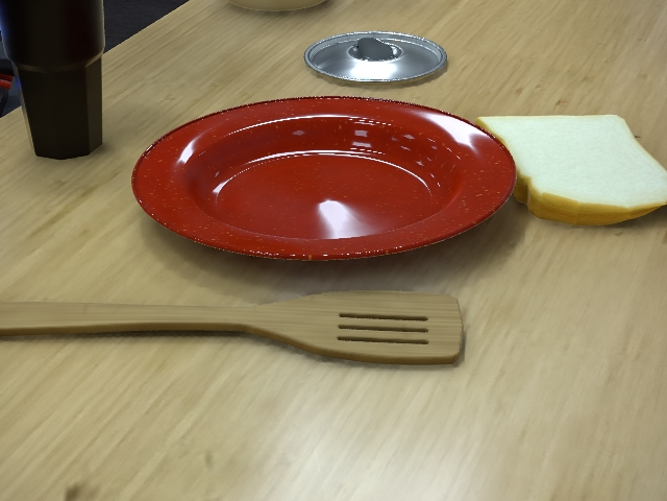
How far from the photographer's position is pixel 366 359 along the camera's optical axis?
69.8 centimetres

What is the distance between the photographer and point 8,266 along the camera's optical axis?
31.46 inches

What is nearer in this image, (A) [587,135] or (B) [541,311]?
(B) [541,311]

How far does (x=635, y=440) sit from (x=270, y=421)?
18.3 centimetres

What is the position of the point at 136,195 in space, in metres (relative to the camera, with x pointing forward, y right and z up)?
(0.825, -0.127, 0.035)

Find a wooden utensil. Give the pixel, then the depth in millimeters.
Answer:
(344,336), 713 millimeters

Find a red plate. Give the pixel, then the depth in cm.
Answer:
[289, 193], 87.9 cm

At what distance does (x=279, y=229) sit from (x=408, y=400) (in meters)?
0.200

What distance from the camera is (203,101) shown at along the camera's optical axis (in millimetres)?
1030

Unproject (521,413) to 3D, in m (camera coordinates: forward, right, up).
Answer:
(0.662, 0.097, -0.084)

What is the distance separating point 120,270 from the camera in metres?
0.794

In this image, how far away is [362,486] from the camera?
612 mm

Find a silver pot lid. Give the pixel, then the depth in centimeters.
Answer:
(338, 50), 110.7 centimeters

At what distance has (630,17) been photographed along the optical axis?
120.4cm

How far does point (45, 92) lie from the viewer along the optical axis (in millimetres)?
904

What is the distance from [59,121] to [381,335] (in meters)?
0.330

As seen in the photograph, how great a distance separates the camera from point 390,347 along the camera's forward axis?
70.4 centimetres

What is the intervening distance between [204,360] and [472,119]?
0.376 meters

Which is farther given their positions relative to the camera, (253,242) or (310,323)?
(253,242)

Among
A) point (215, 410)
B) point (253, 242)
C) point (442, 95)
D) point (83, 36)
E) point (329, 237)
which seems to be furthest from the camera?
point (442, 95)
